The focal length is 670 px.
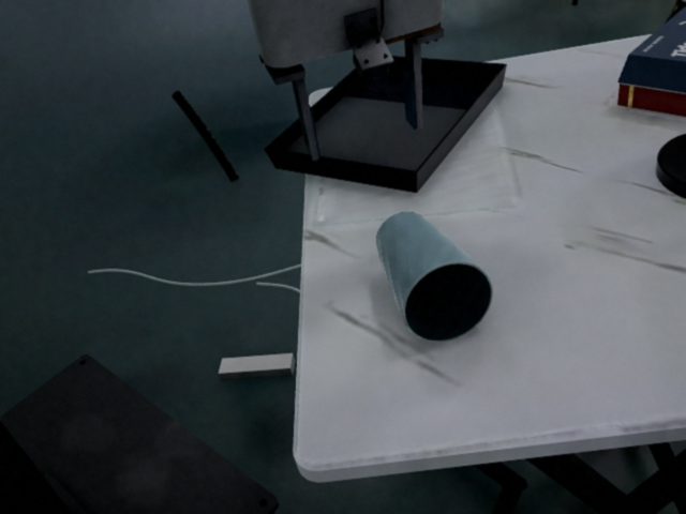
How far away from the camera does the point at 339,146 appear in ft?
2.934

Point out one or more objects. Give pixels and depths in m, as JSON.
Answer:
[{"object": "cup", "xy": [435, 286], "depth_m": 0.663}, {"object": "white power strip", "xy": [238, 364], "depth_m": 1.610}]

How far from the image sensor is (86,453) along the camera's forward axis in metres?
1.148

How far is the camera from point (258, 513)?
100.4 cm

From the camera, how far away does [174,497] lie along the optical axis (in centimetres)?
105.1

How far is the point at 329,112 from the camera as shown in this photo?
0.976 metres

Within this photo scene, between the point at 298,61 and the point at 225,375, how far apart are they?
117.4 centimetres

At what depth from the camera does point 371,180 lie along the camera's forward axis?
826 mm

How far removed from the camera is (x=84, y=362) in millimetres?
1329

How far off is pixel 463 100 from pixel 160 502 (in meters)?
0.767

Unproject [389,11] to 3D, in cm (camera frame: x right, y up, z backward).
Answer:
(3.8, 19.9, -54.0)

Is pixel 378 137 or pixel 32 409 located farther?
pixel 32 409

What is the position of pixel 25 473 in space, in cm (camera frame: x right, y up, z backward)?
(-43.4, -29.6, -91.1)

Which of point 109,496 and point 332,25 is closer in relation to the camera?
point 332,25

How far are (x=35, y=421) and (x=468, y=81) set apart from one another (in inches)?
38.07

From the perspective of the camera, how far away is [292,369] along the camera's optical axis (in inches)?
62.49

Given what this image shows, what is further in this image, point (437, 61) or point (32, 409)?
point (32, 409)

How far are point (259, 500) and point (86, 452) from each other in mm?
343
